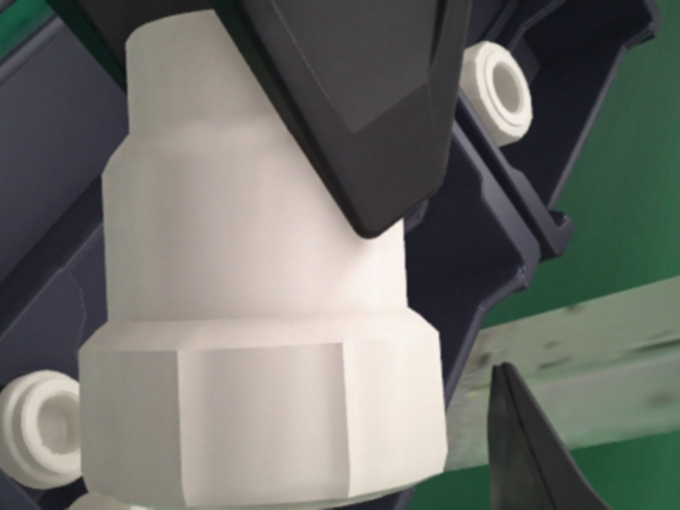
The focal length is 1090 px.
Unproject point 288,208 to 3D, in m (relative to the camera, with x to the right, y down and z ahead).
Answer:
(-0.006, -0.005, 0.119)

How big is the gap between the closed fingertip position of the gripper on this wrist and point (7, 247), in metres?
0.22

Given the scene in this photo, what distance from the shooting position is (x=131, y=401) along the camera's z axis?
11.8cm

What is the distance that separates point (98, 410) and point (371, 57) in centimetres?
5.0

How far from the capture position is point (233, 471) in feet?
0.37

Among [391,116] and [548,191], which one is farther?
[548,191]

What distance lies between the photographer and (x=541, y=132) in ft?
1.95

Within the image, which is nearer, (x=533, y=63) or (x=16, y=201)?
(x=16, y=201)

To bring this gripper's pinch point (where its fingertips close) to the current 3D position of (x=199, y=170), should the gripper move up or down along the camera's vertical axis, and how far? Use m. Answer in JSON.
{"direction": "up", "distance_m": 0.030}

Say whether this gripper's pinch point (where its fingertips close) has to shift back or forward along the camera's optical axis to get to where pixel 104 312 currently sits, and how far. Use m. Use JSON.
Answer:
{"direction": "forward", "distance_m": 0.219}

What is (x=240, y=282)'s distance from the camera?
118 millimetres

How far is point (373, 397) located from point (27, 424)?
0.592 ft

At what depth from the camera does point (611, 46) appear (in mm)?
646

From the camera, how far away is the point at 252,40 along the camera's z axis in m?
0.11

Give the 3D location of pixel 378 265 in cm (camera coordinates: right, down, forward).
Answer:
(0.4, 0.1, 12.5)

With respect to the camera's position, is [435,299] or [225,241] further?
[435,299]

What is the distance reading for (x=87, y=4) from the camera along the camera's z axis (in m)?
0.15

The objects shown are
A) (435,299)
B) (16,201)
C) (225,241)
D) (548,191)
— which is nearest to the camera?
(225,241)

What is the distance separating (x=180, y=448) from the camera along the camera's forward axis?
4.48 inches

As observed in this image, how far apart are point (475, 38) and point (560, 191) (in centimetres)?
14.9

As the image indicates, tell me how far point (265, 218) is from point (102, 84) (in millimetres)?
305

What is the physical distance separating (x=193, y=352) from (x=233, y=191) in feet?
0.06

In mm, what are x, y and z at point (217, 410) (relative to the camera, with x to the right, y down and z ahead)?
(-13, 16, 114)

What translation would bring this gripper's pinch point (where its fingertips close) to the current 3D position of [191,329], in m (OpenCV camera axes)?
(-0.001, -0.013, -0.042)

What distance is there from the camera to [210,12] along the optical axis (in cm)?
12.3

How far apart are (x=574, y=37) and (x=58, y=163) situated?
0.39 metres

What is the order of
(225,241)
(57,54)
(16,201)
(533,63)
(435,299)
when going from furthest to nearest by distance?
(533,63)
(435,299)
(57,54)
(16,201)
(225,241)
